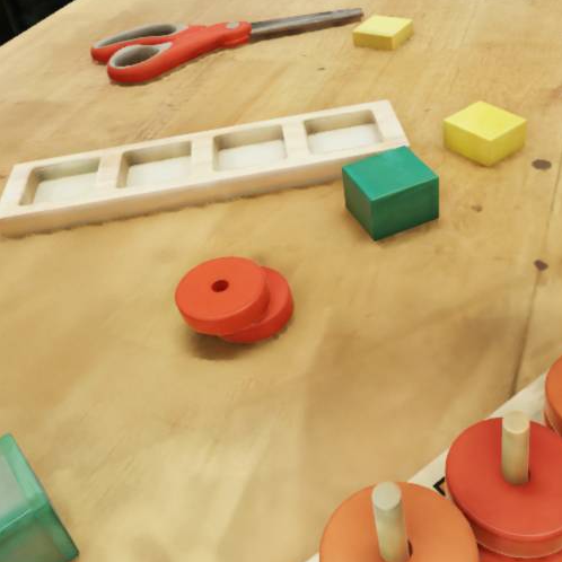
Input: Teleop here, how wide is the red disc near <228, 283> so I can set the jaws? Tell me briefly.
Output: Approximately 0.036 m.
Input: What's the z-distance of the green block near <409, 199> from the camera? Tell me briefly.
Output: Maybe 0.314 m.
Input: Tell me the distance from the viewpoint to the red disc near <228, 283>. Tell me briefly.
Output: 0.281 m, roughly.
